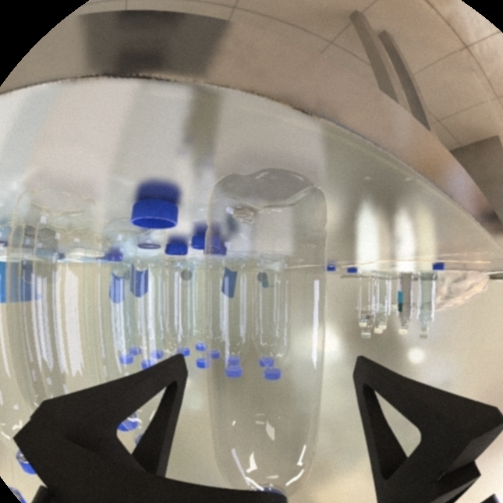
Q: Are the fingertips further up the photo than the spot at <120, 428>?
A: Yes.
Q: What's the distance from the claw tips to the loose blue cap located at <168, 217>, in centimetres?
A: 10 cm.
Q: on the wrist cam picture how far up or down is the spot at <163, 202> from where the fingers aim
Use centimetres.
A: Move 8 cm up.
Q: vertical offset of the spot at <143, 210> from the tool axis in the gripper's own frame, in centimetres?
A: Move the gripper 8 cm up.
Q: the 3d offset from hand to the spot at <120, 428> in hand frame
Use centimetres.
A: 16 cm to the left, 12 cm down and 2 cm forward.
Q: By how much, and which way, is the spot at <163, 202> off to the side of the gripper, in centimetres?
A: Should be 6 cm to the left.
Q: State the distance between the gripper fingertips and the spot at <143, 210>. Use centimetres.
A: Approximately 11 cm.
